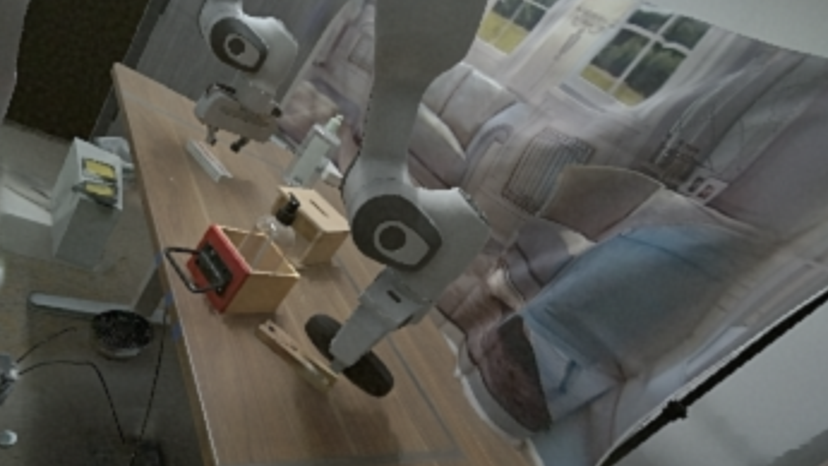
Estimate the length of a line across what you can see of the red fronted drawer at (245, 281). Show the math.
Real span ≈ 16.3 cm
Edges: (197, 245), (277, 305)
Span in the image = √((277 − 197)² + (305 − 245)²) = 100 px
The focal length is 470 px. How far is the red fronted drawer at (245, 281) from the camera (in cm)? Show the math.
Distance from the camera = focal length × real span / span in the image = 470 × 16.3 / 100 = 76.6 cm
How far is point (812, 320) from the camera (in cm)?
138.9
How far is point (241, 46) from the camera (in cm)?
93.5
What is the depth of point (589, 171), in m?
1.00
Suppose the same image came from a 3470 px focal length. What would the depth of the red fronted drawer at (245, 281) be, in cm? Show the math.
Distance from the camera = focal length × real span / span in the image = 3470 × 16.3 / 100 = 565.6 cm
